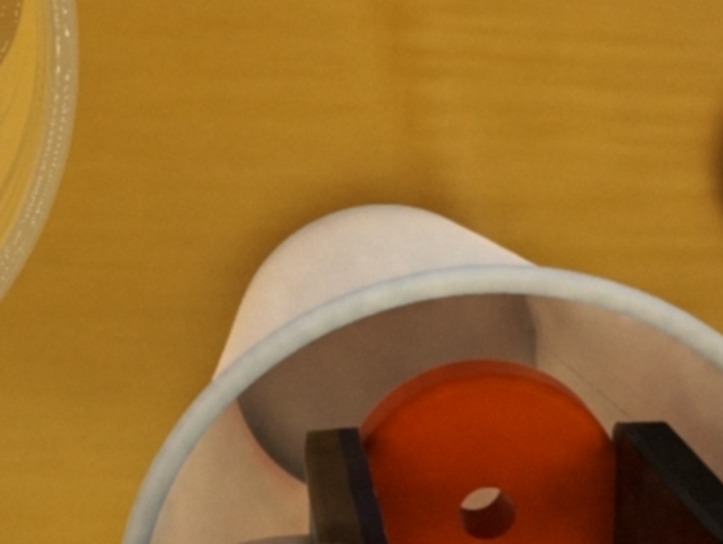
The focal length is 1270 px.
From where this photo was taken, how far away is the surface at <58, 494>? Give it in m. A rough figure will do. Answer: 0.26
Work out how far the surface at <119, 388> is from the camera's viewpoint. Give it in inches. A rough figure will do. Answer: 10
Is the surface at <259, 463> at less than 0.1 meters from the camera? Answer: Nope.
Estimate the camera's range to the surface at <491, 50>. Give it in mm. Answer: 244
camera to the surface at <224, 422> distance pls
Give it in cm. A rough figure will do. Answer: 23
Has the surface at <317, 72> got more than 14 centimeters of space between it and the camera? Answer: Yep.
